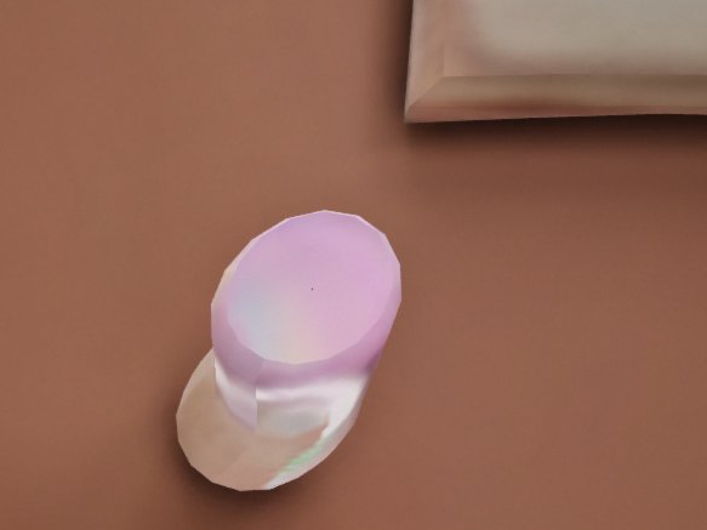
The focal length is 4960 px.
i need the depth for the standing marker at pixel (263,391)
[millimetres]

580

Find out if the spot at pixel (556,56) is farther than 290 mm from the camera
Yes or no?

Yes.

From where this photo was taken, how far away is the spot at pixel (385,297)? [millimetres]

578

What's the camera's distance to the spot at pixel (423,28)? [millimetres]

649

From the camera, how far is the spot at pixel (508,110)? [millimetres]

650

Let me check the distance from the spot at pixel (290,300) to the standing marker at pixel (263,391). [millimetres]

11

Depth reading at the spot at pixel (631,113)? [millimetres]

651

